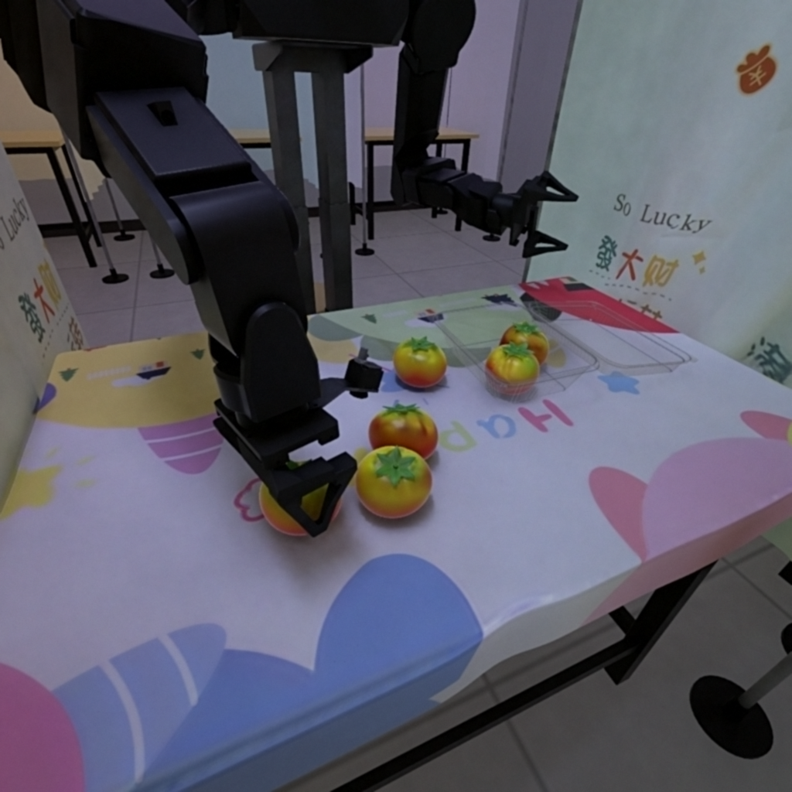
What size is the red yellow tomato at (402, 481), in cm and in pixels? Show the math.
True size ~ 7.3 cm
Edges: (355, 481), (432, 481)
Apparent size = 432 - 355 = 77 px
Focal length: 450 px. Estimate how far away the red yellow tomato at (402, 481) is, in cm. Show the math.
Distance from the camera = focal length * true size / apparent size = 450 * 7.3 / 77 = 42.7 cm
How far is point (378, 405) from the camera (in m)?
0.589
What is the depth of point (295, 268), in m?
0.296
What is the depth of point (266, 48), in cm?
73.4
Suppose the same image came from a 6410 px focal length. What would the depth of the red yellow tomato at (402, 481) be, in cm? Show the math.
Distance from the camera = focal length * true size / apparent size = 6410 * 7.3 / 77 = 607.7 cm
